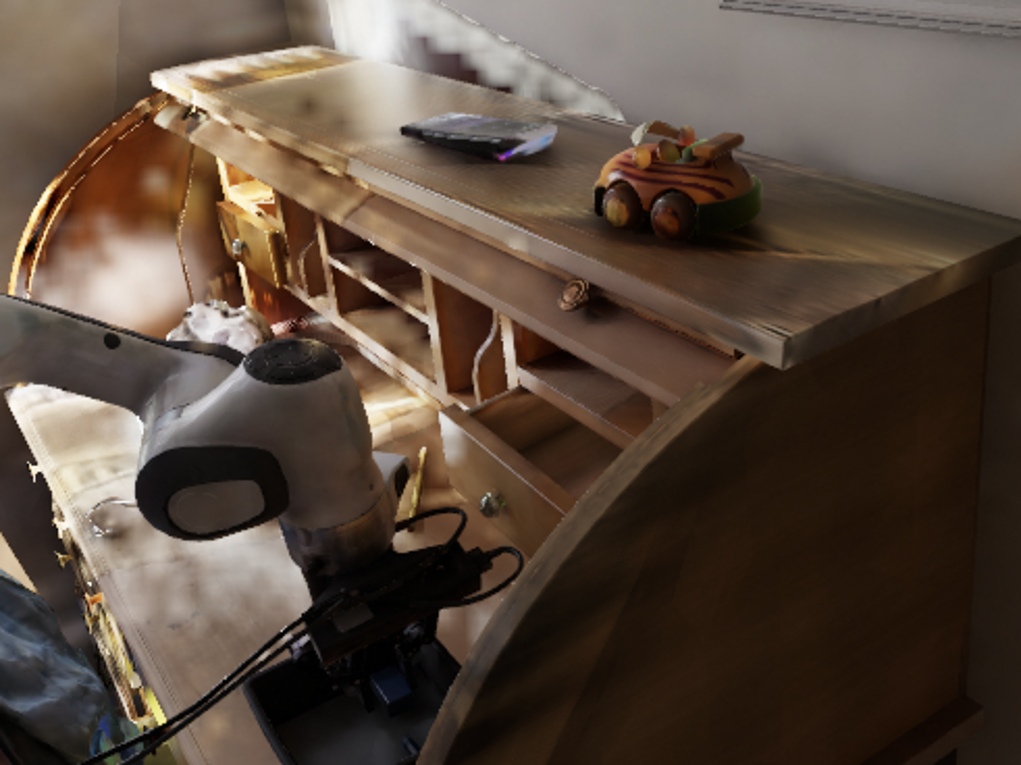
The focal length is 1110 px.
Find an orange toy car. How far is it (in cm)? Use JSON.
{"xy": [716, 190], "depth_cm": 76.4}
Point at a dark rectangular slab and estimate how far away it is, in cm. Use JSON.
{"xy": [450, 136], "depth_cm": 105.1}
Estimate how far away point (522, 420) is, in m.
1.025
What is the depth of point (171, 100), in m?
1.674
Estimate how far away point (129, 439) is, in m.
1.504
